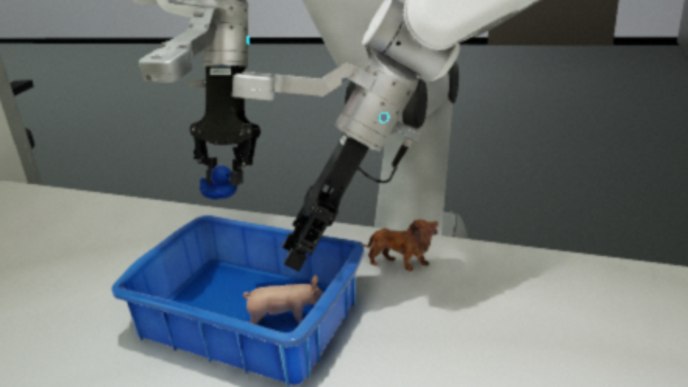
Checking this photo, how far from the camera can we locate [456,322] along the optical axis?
653mm

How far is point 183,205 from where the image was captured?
94.2cm

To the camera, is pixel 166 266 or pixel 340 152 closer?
pixel 340 152

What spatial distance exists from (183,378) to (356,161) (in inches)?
11.49

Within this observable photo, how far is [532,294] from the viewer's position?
0.688 m

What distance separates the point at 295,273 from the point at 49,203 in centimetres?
52.9

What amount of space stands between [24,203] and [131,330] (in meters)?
0.469

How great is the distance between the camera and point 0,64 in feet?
3.439

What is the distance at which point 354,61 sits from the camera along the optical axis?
1056mm

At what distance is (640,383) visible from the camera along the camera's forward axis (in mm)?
564

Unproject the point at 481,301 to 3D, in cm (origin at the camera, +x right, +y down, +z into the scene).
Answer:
(16.0, 12.6, 68.1)

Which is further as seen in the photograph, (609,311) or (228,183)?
(228,183)

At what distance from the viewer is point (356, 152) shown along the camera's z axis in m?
0.596

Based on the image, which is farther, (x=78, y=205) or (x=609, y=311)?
(x=78, y=205)

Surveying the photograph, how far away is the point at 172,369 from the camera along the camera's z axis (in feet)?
2.009

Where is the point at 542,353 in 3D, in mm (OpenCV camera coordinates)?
(203, 164, 604)

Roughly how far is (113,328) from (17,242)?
0.313 meters
